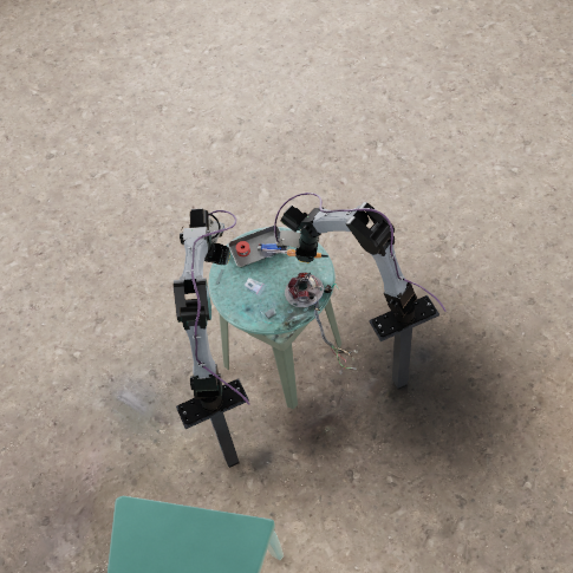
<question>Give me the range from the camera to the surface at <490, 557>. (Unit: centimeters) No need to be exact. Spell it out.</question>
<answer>two hundred ninety-three centimetres</answer>
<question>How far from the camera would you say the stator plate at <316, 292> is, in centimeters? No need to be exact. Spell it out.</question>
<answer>two hundred ninety-three centimetres</answer>
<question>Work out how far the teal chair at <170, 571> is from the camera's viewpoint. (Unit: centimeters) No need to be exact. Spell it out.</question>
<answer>two hundred fifty-seven centimetres</answer>
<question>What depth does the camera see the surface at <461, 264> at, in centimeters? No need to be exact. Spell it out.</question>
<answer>three hundred fifty-three centimetres</answer>
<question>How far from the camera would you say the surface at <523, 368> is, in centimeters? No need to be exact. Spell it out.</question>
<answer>three hundred twenty-eight centimetres</answer>
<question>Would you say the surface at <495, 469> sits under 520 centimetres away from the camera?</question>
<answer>yes</answer>
